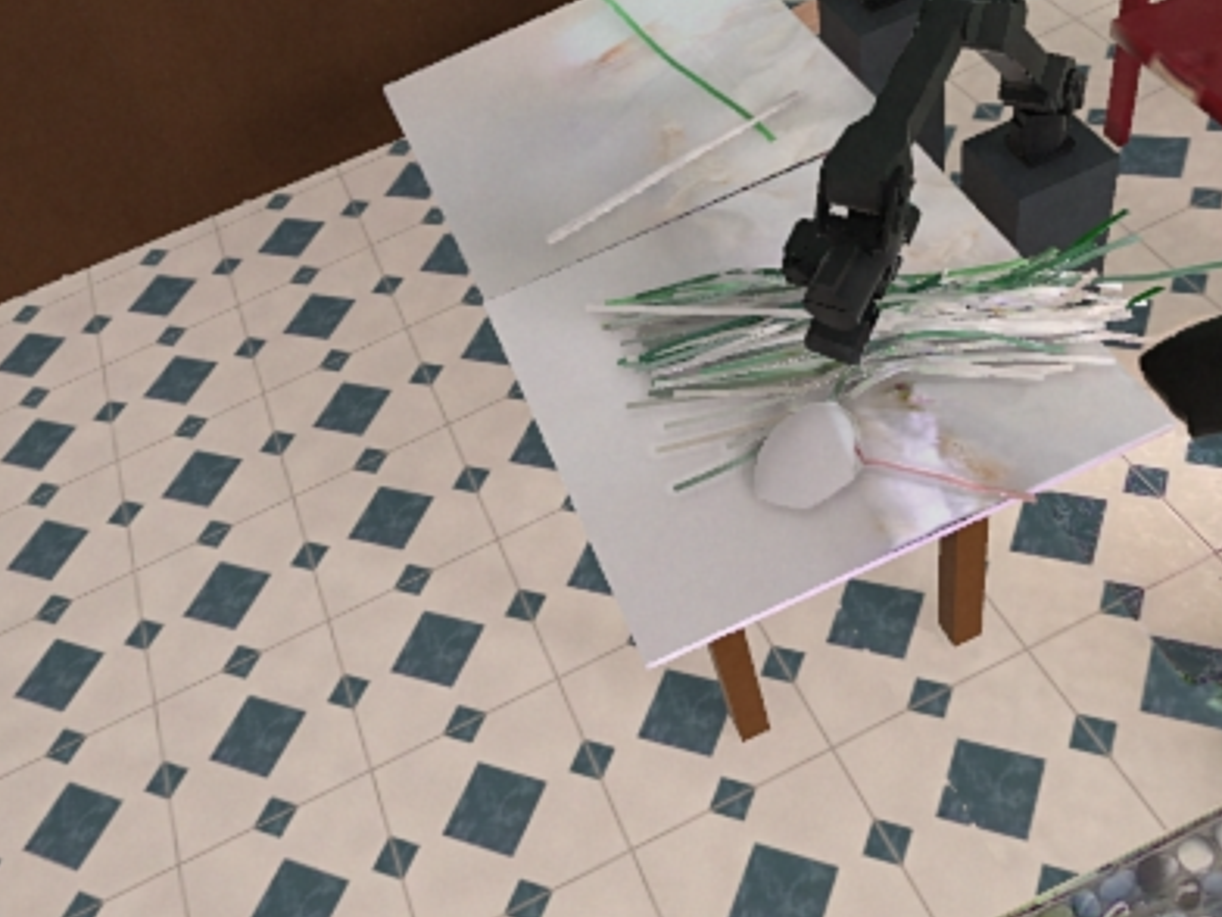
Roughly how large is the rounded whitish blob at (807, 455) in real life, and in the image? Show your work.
Physical size ≈ 12.9 cm
Opposite edges: (754, 483), (859, 430)
Size in the image = √((859 - 754)² + (483 - 430)²) = 118 px
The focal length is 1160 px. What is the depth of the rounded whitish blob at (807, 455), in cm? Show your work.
Distance = focal length × physical size / size in the image = 1160 × 12.9 / 118 = 126.8 cm
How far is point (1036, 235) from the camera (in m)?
1.49
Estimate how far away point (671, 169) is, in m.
1.59
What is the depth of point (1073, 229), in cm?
150.3
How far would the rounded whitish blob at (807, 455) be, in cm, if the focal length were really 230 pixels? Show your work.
Distance = focal length × physical size / size in the image = 230 × 12.9 / 118 = 25.1 cm
